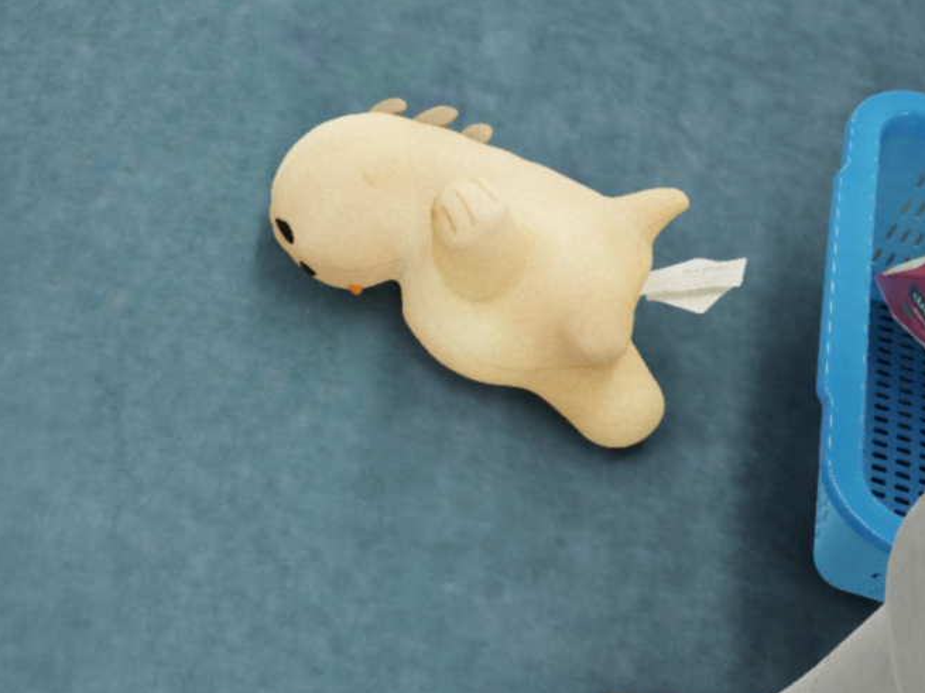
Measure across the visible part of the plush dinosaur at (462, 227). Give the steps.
Real span ≈ 18.4 cm
Edge pixels: (296, 143), (633, 314)
Span in the image = sqrt((633 - 296)^2 + (314 - 143)^2) = 378 px
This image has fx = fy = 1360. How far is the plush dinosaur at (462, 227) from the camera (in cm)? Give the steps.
Depth = focal length * real span / span in the image = 1360 * 18.4 / 378 = 66.2 cm
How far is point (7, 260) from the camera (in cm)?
68.7
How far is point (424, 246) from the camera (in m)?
0.65
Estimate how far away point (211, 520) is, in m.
0.62
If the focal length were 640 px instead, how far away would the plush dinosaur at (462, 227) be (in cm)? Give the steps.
Depth = focal length * real span / span in the image = 640 * 18.4 / 378 = 31.2 cm
